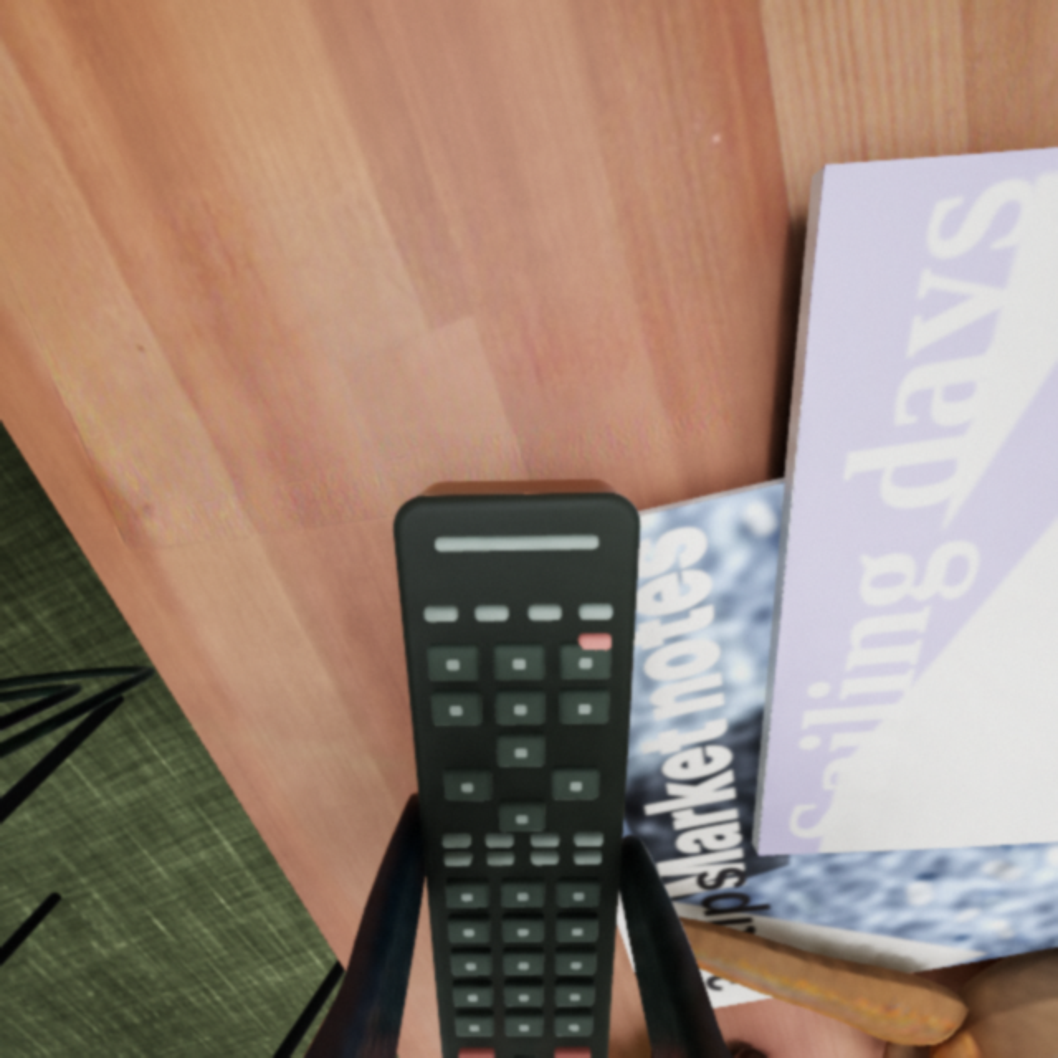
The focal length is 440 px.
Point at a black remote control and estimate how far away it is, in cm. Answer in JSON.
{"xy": [500, 701], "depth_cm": 8.2}
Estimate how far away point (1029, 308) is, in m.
0.105
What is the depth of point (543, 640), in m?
0.081
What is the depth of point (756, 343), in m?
0.124
